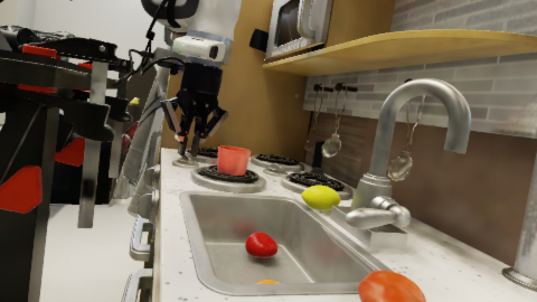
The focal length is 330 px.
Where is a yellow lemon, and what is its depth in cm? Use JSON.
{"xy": [310, 197], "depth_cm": 46.2}
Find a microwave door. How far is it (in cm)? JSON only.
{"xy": [304, 16], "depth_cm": 55.6}
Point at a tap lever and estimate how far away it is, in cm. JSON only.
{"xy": [394, 209], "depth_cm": 36.0}
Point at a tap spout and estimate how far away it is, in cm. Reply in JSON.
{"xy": [420, 87], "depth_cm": 36.2}
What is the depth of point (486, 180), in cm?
40.6
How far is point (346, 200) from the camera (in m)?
0.55
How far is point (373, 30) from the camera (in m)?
0.57
